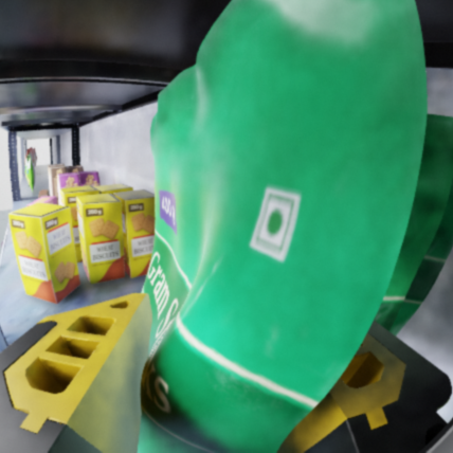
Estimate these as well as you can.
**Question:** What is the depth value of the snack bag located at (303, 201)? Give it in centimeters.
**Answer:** Around 3.5 centimeters.

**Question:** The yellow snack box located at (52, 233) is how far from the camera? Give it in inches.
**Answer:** Around 16.2 inches.

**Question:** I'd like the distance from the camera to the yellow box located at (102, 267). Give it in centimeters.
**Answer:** Around 50.3 centimeters.

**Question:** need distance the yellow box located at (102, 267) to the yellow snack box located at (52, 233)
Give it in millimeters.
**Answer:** Around 134 millimeters.

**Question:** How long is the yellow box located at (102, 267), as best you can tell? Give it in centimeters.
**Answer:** Around 17.8 centimeters.

